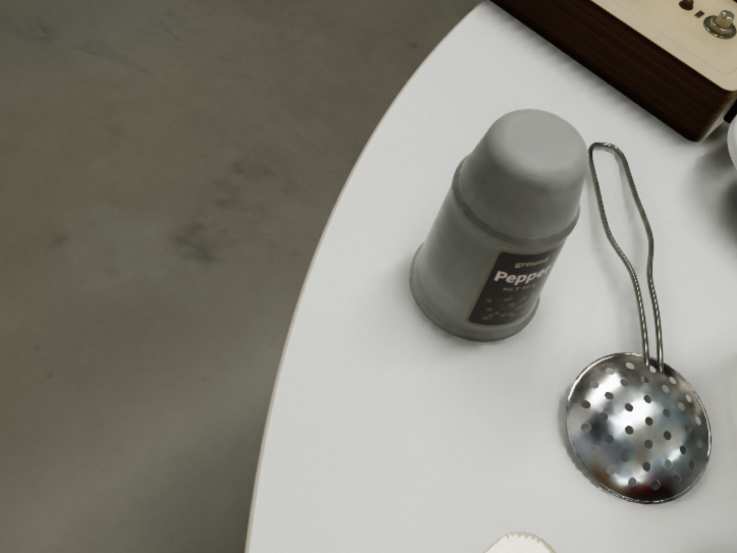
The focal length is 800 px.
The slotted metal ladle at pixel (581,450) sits 24.4 centimetres from the camera.
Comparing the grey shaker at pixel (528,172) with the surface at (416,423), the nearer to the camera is the grey shaker at pixel (528,172).
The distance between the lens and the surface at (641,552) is 23.3 centimetres.
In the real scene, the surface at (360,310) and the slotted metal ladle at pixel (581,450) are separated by 8.1 centimetres, point to point.
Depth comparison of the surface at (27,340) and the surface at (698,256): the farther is the surface at (27,340).
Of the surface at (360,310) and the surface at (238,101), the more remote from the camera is the surface at (238,101).
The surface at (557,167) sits 21.3 centimetres from the camera.
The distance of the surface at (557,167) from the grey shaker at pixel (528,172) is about 0.8 centimetres.
